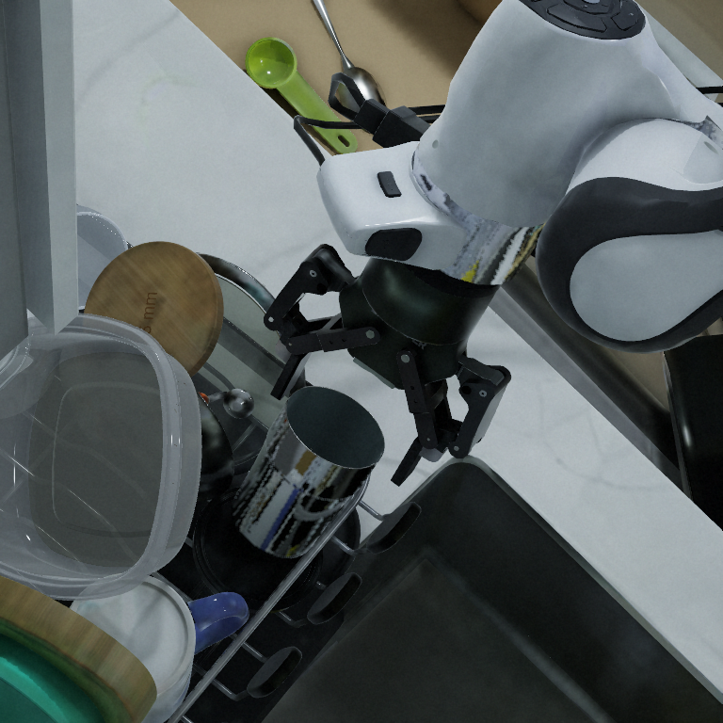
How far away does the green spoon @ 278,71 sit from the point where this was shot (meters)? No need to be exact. 2.2 meters
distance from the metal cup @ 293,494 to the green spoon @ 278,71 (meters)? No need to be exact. 0.6 meters
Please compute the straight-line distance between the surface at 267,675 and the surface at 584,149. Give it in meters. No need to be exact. 0.4 meters
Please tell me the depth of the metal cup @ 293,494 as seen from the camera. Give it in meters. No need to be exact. 1.7 meters
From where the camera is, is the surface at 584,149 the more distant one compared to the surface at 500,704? no
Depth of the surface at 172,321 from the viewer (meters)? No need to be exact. 1.7 meters
